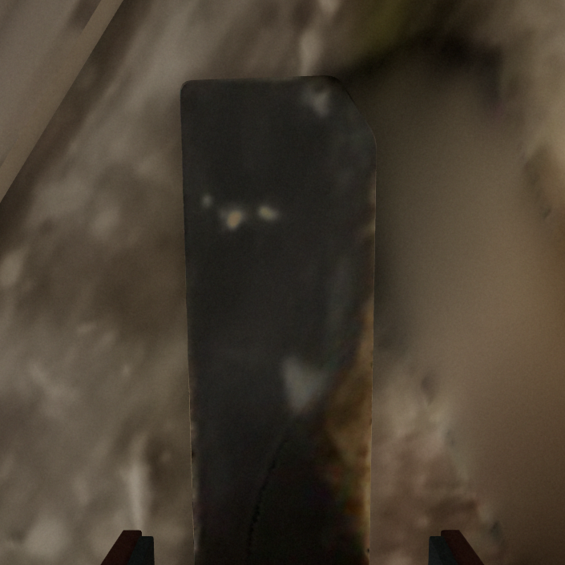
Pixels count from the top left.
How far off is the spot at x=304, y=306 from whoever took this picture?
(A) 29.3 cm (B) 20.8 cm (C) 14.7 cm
(C) 14.7 cm
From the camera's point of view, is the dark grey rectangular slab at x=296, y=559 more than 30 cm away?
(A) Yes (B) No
(B) No
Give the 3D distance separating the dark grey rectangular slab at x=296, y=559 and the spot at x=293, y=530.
0.8 cm.
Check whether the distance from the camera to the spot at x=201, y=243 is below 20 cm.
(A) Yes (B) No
(A) Yes
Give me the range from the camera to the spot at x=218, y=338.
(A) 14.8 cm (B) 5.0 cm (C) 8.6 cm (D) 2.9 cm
(A) 14.8 cm
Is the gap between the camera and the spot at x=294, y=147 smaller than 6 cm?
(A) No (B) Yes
(A) No
